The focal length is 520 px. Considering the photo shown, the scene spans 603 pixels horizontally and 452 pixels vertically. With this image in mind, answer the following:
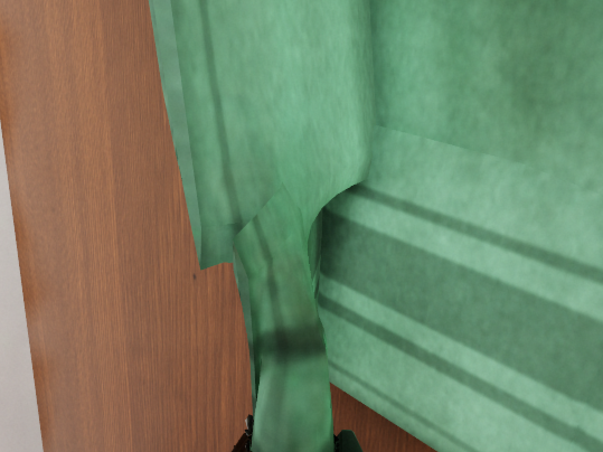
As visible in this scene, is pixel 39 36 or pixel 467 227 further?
pixel 39 36

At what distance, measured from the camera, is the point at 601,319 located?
104mm

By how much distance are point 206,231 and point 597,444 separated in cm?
9.5

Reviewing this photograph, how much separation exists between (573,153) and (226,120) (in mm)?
69

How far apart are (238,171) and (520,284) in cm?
7.0

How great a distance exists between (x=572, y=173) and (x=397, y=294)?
54mm

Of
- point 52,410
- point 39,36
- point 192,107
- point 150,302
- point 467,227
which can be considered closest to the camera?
point 192,107

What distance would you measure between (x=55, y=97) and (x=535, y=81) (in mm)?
253

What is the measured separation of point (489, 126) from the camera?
11.2 centimetres

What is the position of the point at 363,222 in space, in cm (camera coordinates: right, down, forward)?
(1.7, -0.1, 13.9)

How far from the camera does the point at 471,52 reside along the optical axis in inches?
4.36

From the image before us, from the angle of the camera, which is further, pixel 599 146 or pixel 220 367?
pixel 220 367

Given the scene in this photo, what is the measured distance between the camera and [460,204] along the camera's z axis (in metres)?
0.119

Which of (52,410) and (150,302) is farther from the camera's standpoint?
(52,410)

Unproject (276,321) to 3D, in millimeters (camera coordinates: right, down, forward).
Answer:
(-4, 15, 81)

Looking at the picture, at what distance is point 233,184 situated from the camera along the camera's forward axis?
3.16 inches

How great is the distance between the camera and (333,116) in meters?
0.112

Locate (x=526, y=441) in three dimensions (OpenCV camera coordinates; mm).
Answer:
(53, 50, 122)

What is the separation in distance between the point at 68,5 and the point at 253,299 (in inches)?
9.06

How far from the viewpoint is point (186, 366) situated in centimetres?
24.0

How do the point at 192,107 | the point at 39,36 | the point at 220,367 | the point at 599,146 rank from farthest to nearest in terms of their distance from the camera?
the point at 39,36 → the point at 220,367 → the point at 599,146 → the point at 192,107

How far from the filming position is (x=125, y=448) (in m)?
0.310

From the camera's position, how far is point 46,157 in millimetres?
305
